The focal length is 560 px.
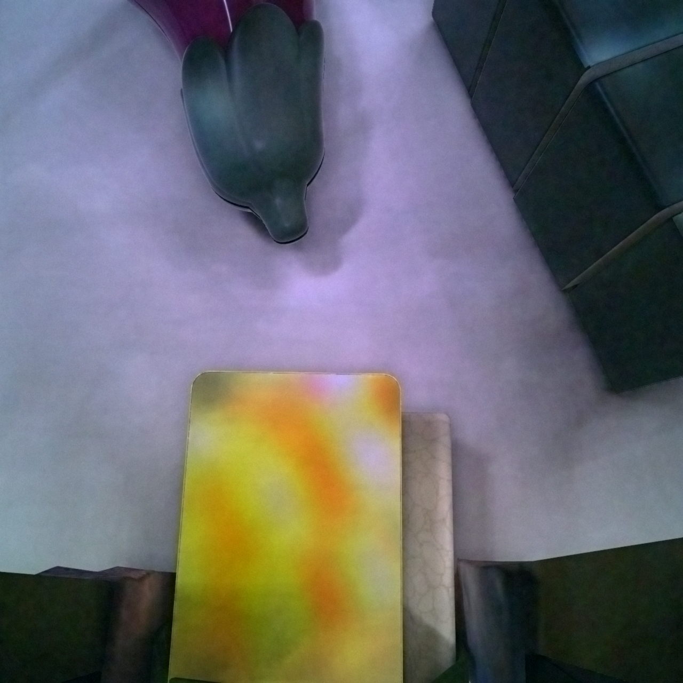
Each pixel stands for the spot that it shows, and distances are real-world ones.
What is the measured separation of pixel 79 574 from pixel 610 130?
0.090 m

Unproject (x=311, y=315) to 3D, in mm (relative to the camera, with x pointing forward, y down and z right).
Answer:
(110, -5, -6)

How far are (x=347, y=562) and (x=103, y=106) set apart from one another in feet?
0.350

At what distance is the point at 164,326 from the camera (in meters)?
0.109

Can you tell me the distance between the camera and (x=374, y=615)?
64mm

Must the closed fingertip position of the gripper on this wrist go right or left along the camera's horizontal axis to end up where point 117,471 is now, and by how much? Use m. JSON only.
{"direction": "left", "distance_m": 0.038}

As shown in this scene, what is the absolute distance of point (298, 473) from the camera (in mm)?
67

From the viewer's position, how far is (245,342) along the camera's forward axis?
0.109m

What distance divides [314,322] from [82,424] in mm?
48

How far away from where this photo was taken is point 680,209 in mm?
80

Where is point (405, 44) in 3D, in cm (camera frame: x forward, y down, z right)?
(12.3, -6.5, 1.4)

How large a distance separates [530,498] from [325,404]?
54mm

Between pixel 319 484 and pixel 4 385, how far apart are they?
0.243 ft

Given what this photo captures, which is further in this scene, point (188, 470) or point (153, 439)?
point (153, 439)

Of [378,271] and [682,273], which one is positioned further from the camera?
[378,271]

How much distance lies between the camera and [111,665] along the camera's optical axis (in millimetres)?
62

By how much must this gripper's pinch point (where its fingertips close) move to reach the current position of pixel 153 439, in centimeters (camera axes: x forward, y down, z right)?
(1.4, -2.3, -3.2)

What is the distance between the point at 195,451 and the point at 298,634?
2.4cm

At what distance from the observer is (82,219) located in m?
0.114

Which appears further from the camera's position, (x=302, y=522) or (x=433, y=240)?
(x=433, y=240)

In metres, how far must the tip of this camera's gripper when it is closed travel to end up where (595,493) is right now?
0.053

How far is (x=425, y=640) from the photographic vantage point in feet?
0.247

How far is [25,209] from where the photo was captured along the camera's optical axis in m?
0.115

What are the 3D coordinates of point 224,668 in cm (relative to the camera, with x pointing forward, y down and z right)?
(6.3, 3.7, -1.3)

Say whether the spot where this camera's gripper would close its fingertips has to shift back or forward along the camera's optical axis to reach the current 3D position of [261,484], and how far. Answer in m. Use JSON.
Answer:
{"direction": "back", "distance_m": 0.023}
